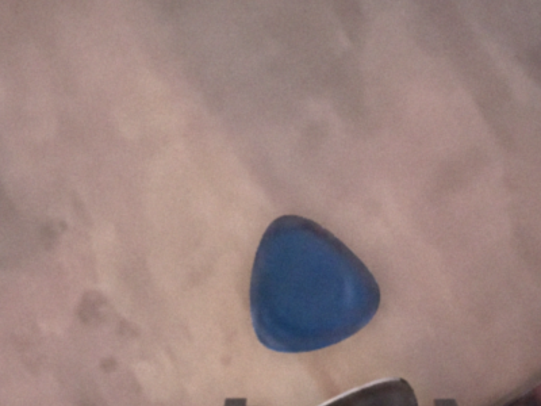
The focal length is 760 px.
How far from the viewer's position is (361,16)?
0.187 metres

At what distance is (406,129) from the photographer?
7.15 inches

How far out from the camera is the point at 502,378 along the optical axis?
169mm

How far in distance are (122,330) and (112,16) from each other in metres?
0.076

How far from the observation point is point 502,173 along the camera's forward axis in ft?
0.587

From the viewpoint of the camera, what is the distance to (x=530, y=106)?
18.2cm

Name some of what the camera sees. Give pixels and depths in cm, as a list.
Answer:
- blue pry pick (321, 310): 17.2 cm

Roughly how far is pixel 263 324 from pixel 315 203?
0.101 feet

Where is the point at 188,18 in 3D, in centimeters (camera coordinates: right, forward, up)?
(-2.0, 18.8, 4.5)

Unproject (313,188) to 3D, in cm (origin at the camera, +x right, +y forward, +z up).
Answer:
(1.0, 17.9, 0.3)

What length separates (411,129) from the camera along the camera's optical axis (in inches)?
7.15

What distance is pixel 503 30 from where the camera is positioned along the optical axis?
0.610 feet

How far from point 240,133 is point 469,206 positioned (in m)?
0.057

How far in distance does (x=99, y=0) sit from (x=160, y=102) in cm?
3.0

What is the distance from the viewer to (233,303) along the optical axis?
0.174 meters
